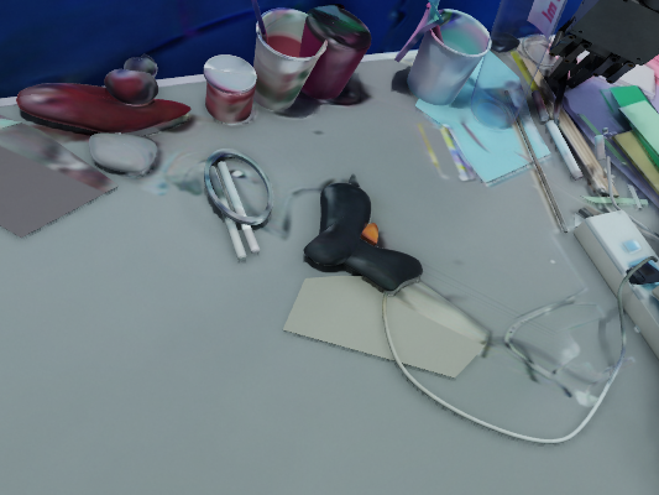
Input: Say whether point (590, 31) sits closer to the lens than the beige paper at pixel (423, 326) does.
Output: Nope.
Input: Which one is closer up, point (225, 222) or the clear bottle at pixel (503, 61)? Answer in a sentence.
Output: Point (225, 222) is closest.
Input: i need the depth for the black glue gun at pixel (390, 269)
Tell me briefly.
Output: Maybe 25.1 inches.
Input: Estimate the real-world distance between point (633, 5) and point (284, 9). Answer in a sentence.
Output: I'd say 13.4 inches.
